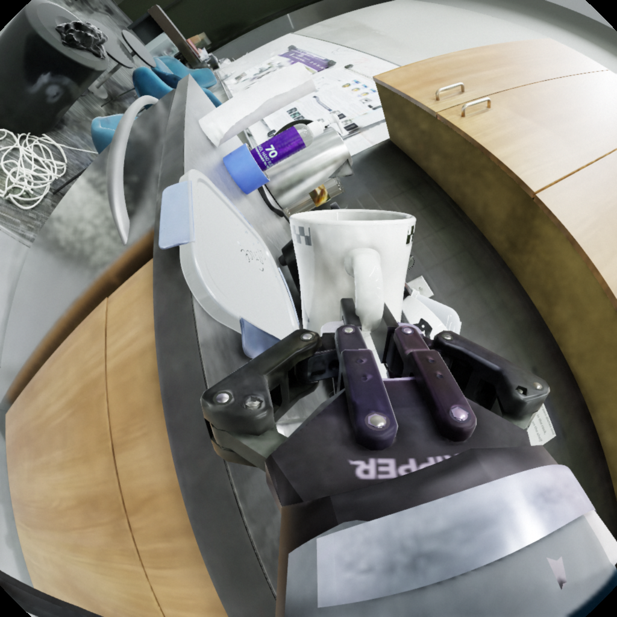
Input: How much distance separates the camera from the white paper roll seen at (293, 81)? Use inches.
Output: 14.6 in
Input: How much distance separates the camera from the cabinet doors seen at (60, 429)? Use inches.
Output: 9.2 in
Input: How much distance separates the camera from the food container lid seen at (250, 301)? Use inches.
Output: 9.0 in
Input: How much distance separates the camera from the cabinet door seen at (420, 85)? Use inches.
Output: 24.8 in
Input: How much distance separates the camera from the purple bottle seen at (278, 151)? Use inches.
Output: 17.1 in
